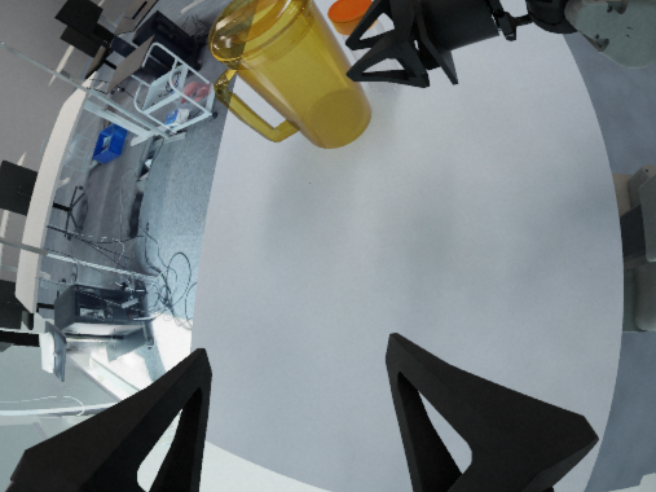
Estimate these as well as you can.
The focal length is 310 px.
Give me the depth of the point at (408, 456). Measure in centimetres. 8.5 cm
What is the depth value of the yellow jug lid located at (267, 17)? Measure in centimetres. 26.9 cm
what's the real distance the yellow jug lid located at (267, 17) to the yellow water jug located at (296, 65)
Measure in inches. 2.8 in
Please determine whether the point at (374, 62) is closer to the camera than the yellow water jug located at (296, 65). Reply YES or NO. YES
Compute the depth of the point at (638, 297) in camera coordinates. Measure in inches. 23.6 in
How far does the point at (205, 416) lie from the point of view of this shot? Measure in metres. 0.092 m
